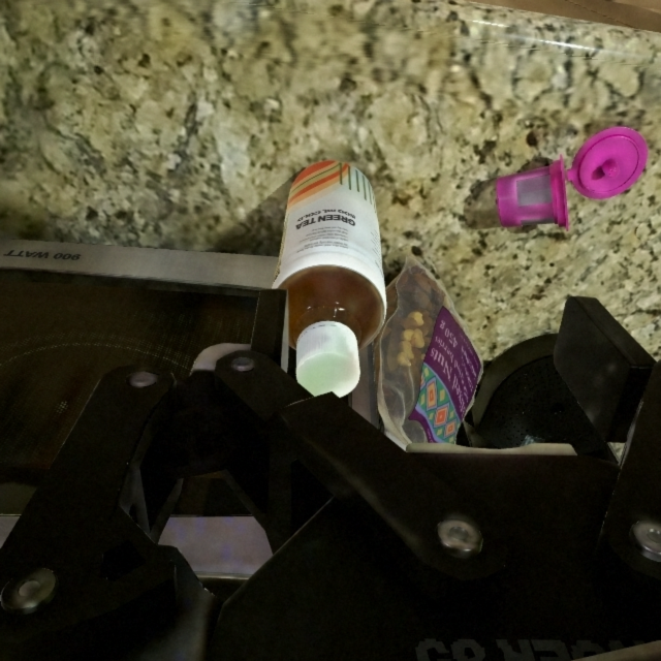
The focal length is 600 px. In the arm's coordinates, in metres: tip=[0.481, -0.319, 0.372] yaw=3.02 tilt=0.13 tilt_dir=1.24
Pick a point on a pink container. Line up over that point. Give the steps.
Pink container: at (618, 165)
Spot straight below the gripper: (372, 81)
Gap right in the image ≈ 0.175 m
Gap up in the image ≈ -0.044 m
Image right, in the arm's axes = (cos(yaw), sin(yaw)) = (cos(3.02), sin(3.02)) = (-0.993, 0.121)
Image up, in the arm's axes = (-sin(yaw), cos(yaw)) = (-0.121, -0.993)
Move = gap right × image right + gap up × image up = 0.175 × (-0.993, 0.121) + (-0.044) × (-0.121, -0.993) = (-0.168, 0.065) m
Target = tip + move = (0.481, -0.319) + (-0.168, 0.065) = (0.313, -0.254) m
Distance to move = √((-0.168)² + 0.065²) = 0.180 m
Lined up before moving (within 0.02 m)? 0.180 ≥ 0.02, so no
